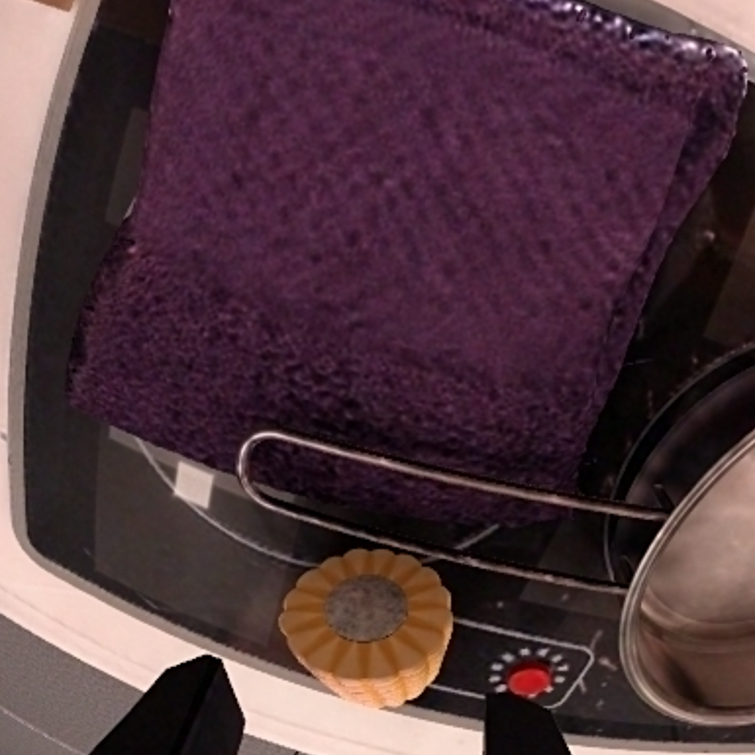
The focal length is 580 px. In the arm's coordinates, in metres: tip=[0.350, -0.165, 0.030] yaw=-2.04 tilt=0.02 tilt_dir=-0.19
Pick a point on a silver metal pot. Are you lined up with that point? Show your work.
Silver metal pot: pixel (734, 603)
Spot straight below the gripper: (362, 691)
Gap right in the image ~ 0.094 m
Gap up in the image ~ -0.013 m, ignoring height (the point only appears above the landing spot because of the viewpoint)
Image right, in the arm's axes = (cos(yaw), sin(yaw)) = (cos(-2.04), sin(-2.04)) = (-0.452, -0.892)
Image up, in the arm's axes = (-sin(yaw), cos(yaw)) = (0.892, -0.452)
Move = gap right * image right + gap up * image up = 0.094 * (-0.452, -0.892) + (-0.013) * (0.892, -0.452) = (-0.054, -0.078) m
New position = tip + move = (0.350, -0.165) + (-0.054, -0.078) = (0.296, -0.243) m
Length of the move = sqrt((-0.054)**2 + (-0.078)**2) = 0.095 m
Lined up (within 0.02 m)? 0.095 >= 0.02, so no
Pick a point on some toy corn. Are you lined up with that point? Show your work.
Toy corn: pixel (355, 610)
Spot straight below the gripper: (362, 691)
Gap right in the image ~ -0.002 m
Gap up in the image ~ 0.009 m
Image right, in the arm's axes = (cos(yaw), sin(yaw)) = (cos(-2.04), sin(-2.04)) = (-0.452, -0.892)
Image up, in the arm's axes = (-sin(yaw), cos(yaw)) = (0.892, -0.452)
Move = gap right * image right + gap up * image up = -0.002 * (-0.452, -0.892) + 0.009 * (0.892, -0.452) = (0.009, -0.002) m
New position = tip + move = (0.350, -0.165) + (0.009, -0.002) = (0.359, -0.167) m
Length of the move = sqrt(0.009**2 + (-0.002)**2) = 0.009 m
Lined up (within 0.02 m)? 0.009 < 0.02, so yes
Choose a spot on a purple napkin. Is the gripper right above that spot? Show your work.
Purple napkin: pixel (446, 179)
Spot straight below the gripper: (362, 691)
Gap right in the image ~ 0.018 m
Gap up in the image ~ 0.095 m
Image right, in the arm's axes = (cos(yaw), sin(yaw)) = (cos(-2.04), sin(-2.04)) = (-0.452, -0.892)
Image up, in the arm's axes = (-sin(yaw), cos(yaw)) = (0.892, -0.452)
Move = gap right * image right + gap up * image up = 0.018 * (-0.452, -0.892) + 0.095 * (0.892, -0.452) = (0.077, -0.059) m
New position = tip + move = (0.350, -0.165) + (0.077, -0.059) = (0.427, -0.224) m
Length of the move = sqrt(0.077**2 + (-0.059)**2) = 0.097 m
Lined up (within 0.02 m)? 0.097 >= 0.02, so no
